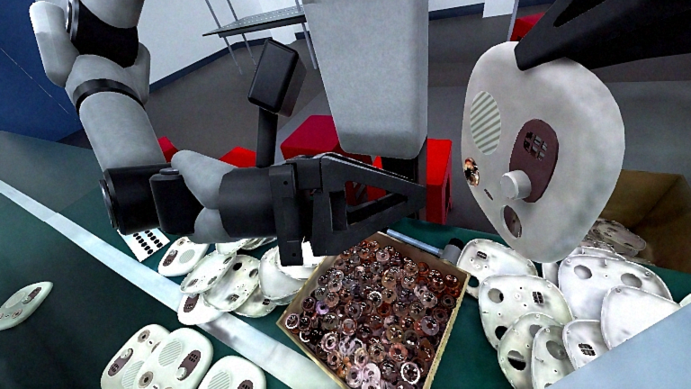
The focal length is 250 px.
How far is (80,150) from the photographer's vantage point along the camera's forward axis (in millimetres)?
1245

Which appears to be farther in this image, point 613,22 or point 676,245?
point 676,245

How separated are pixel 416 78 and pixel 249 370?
493 mm

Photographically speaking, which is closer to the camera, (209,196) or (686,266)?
(209,196)

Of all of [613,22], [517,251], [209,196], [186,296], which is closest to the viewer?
[613,22]

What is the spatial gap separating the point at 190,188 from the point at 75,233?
2.852ft

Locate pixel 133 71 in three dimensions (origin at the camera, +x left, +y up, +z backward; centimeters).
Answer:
(30.3, 17.6, -35.4)

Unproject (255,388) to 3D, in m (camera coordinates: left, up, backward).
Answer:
(0.124, -0.269, -0.343)

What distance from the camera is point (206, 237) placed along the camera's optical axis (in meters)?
0.196

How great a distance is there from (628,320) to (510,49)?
374 mm

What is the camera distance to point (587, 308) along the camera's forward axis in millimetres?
323

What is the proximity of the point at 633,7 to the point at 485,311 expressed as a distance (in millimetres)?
365

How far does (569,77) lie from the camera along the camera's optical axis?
0.288ft

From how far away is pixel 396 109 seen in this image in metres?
0.404

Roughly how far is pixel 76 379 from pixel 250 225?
0.548 meters

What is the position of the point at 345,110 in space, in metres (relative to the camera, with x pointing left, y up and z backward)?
(-0.001, 0.152, -0.448)

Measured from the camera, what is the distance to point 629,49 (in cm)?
8.1

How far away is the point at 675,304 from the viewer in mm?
288

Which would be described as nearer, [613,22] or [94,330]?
[613,22]

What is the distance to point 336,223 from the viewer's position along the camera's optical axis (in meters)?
0.171

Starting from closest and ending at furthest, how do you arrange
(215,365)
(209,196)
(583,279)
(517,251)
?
(517,251), (209,196), (583,279), (215,365)

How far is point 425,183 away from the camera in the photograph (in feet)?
2.488

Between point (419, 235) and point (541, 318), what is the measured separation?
0.206 metres
